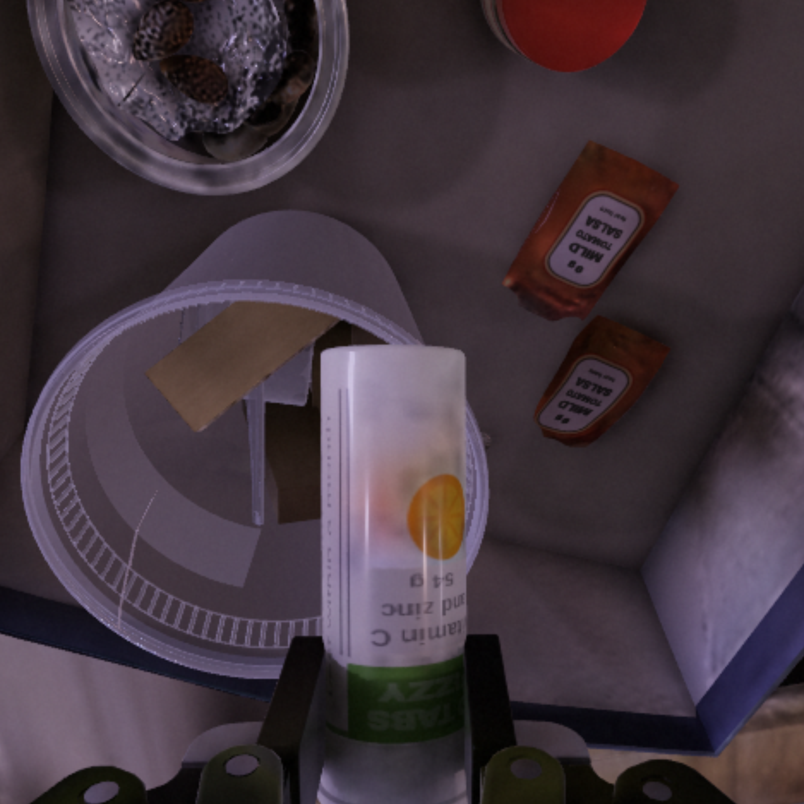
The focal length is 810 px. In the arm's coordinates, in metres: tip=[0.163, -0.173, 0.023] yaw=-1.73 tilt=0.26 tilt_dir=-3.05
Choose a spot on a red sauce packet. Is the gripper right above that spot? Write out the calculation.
Red sauce packet: pixel (585, 266)
Where the gripper would land: (395, 632)
Gap right in the image ≈ 0.082 m
Gap up in the image ≈ 0.020 m
Image right, in the arm's axes = (cos(yaw), sin(yaw)) = (cos(-1.73), sin(-1.73)) = (-0.159, -0.987)
Image up, in the arm's axes = (-sin(yaw), cos(yaw)) = (0.987, -0.159)
Move = gap right × image right + gap up × image up = 0.082 × (-0.159, -0.987) + 0.020 × (0.987, -0.159) = (0.007, -0.084) m
New position = tip + move = (0.163, -0.173) + (0.007, -0.084) = (0.170, -0.257) m
Distance to move = √(0.007² + (-0.084)²) = 0.084 m
Lined up (within 0.02 m)? 0.084 ≥ 0.02, so no
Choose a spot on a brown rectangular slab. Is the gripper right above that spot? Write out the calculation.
Brown rectangular slab: pixel (201, 367)
Where the gripper would land: (395, 632)
Gap right in the image ≈ -0.060 m
Gap up in the image ≈ 0.010 m
Image right, in the arm's axes = (cos(yaw), sin(yaw)) = (cos(-1.73), sin(-1.73)) = (-0.159, -0.987)
Image up, in the arm's axes = (-sin(yaw), cos(yaw)) = (0.987, -0.159)
Move = gap right × image right + gap up × image up = -0.060 × (-0.159, -0.987) + 0.010 × (0.987, -0.159) = (0.019, 0.058) m
New position = tip + move = (0.163, -0.173) + (0.019, 0.058) = (0.182, -0.115) m
Distance to move = √(0.019² + 0.058²) = 0.061 m
Lined up (within 0.02 m)? 0.061 ≥ 0.02, so no
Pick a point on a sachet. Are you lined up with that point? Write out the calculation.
Sachet: pixel (564, 412)
Where the gripper would land: (395, 632)
Gap right in the image ≈ 0.079 m
Gap up in the image ≈ -0.047 m (measured in the arm's xy plane; from this camera angle, the point appears above the landing spot)
Image right, in the arm's axes = (cos(yaw), sin(yaw)) = (cos(-1.73), sin(-1.73)) = (-0.159, -0.987)
Image up, in the arm's axes = (-sin(yaw), cos(yaw)) = (0.987, -0.159)
Move = gap right × image right + gap up × image up = 0.079 × (-0.159, -0.987) + (-0.047) × (0.987, -0.159) = (-0.059, -0.071) m
New position = tip + move = (0.163, -0.173) + (-0.059, -0.071) = (0.104, -0.244) m
Distance to move = √((-0.059)² + (-0.071)²) = 0.092 m
Lined up (within 0.02 m)? 0.092 ≥ 0.02, so no
